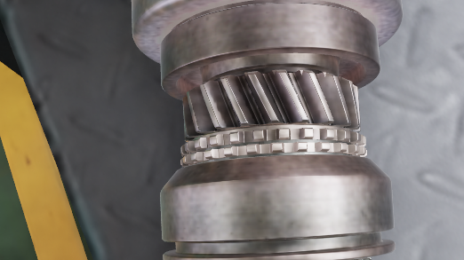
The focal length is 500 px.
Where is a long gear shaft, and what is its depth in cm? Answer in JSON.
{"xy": [308, 201], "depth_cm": 12.0}
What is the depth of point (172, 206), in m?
0.13
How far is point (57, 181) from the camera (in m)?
0.90
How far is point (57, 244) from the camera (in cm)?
87.7
